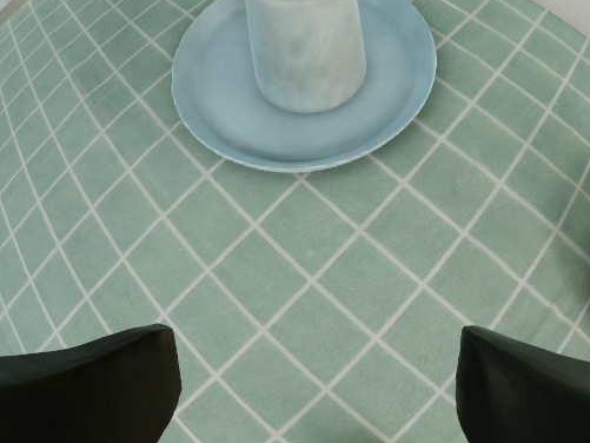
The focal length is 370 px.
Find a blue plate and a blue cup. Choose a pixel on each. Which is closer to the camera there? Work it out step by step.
Blue plate: pixel (240, 120), depth ≈ 23.2 cm
Blue cup: pixel (310, 66), depth ≈ 19.4 cm
Depths: 19.4 < 23.2
Closer to the camera: blue cup
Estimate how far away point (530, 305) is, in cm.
18.2
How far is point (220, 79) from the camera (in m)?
0.25
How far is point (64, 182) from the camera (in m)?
0.23
